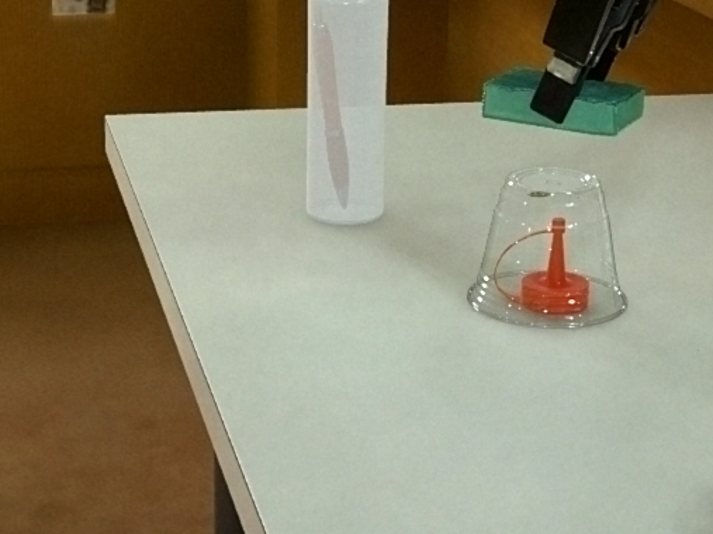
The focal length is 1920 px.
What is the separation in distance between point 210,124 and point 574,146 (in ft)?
0.949

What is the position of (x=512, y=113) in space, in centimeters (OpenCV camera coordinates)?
(8.9, -8.8, 109.4)

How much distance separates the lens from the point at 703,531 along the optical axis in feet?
2.842

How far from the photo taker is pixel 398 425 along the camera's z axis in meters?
0.976

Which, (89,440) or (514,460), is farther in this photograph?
(89,440)

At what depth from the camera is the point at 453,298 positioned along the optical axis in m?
1.154

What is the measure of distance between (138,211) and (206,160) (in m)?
0.113

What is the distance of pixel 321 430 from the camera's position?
96.8 centimetres

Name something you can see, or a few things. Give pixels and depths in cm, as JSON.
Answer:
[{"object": "clear container", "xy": [529, 283], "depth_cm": 110.8}, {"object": "green sponge", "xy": [601, 111], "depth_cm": 107.0}, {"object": "white bottle", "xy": [348, 92], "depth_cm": 125.3}]

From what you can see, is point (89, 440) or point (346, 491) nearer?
point (346, 491)

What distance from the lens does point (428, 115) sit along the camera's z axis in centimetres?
156.8

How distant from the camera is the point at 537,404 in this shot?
3.292 ft

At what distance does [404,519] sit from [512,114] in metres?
0.305

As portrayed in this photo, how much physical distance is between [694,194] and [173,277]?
405 millimetres

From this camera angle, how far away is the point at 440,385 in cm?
102.5

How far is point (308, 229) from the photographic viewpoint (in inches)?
50.27

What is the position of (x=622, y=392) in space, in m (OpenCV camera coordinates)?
(0.142, 0.067, 1.019)
